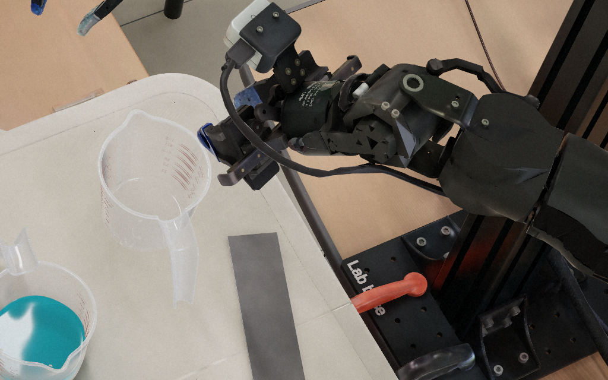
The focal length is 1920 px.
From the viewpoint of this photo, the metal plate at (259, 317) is 161 centimetres away.
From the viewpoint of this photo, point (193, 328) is 160 centimetres away.
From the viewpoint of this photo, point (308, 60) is 150 centimetres away.
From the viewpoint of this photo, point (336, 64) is 200 centimetres away.
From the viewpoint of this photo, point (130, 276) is 161 centimetres away.
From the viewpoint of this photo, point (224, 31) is 291 centimetres away.
